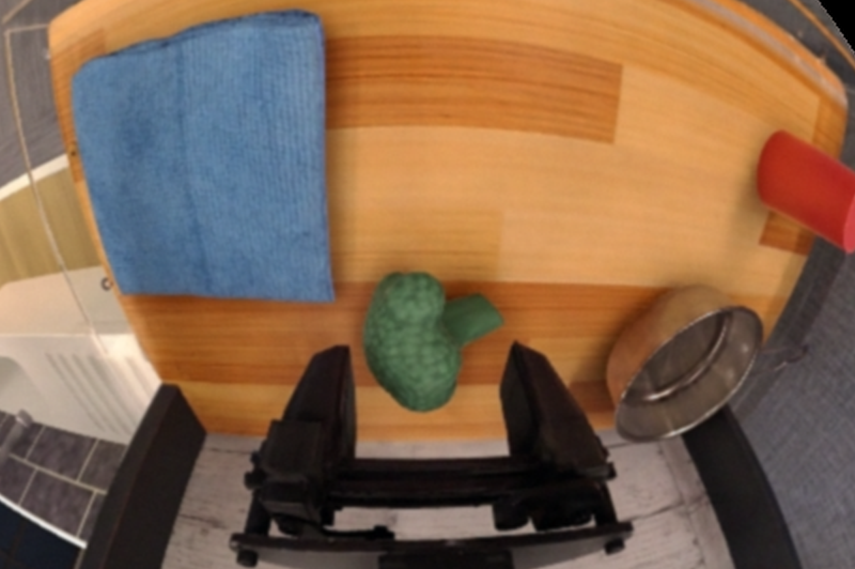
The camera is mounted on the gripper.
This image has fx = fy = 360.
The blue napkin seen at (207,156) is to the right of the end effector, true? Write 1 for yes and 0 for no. 0
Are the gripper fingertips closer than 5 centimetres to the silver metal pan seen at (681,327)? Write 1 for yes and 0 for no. 0
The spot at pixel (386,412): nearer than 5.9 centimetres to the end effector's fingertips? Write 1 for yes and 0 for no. 0
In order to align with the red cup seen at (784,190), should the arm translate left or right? Right
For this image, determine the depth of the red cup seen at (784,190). 8.6 centimetres
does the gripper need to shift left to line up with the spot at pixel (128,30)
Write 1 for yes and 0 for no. 1
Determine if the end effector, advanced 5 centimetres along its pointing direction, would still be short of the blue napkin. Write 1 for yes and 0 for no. 0
